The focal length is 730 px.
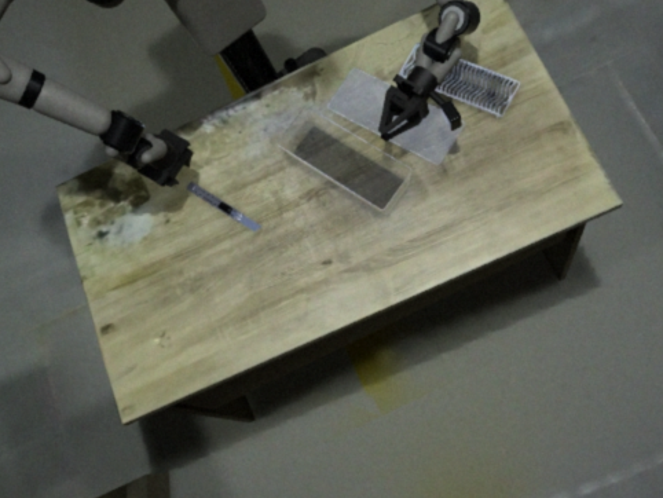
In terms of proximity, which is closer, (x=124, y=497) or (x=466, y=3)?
(x=466, y=3)

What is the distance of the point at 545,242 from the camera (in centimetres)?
178.8

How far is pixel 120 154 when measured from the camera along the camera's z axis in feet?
4.252

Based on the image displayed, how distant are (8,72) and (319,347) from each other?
947 mm

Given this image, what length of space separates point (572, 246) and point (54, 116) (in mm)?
1225

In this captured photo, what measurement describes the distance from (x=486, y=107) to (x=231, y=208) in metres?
0.575

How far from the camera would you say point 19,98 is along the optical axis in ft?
3.902

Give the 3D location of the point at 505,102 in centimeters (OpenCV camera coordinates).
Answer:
(35.7, -30.0, 150.4)

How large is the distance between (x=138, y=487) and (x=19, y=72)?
1.313 m

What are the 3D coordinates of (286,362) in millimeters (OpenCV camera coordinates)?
(-109, 276, 1782)

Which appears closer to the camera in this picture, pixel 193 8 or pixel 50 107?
pixel 50 107

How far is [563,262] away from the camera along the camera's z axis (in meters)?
1.973

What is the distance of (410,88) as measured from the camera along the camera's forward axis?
4.483 ft

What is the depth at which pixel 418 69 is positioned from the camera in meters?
1.382

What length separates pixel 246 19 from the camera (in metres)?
1.572

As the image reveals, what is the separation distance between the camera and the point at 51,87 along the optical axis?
3.954 feet

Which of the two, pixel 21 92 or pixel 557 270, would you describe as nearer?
pixel 21 92
